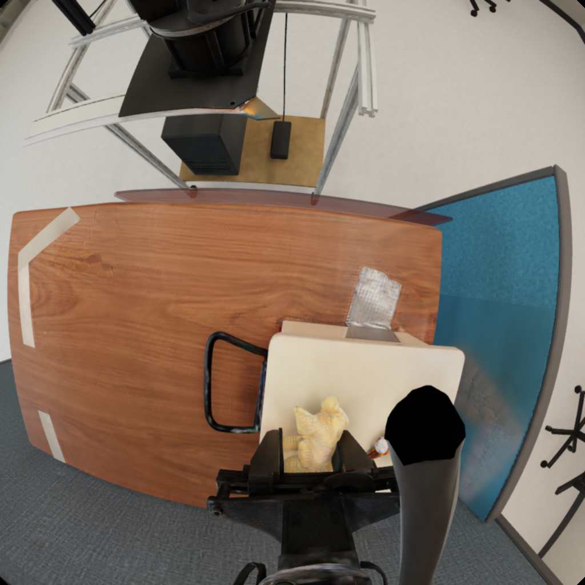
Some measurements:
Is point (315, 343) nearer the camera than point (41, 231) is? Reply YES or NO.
YES

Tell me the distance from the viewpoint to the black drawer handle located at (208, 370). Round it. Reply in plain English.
Estimated at 9 in.

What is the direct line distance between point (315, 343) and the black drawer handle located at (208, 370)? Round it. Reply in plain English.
About 4 in.

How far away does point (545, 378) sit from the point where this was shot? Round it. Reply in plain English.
Roughly 9 in.

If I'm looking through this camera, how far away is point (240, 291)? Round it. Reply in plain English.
Looks like 11 in.

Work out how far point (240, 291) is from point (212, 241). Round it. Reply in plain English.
I'd say 2 in.

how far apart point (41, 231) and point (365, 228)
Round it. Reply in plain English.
Roughly 16 in.

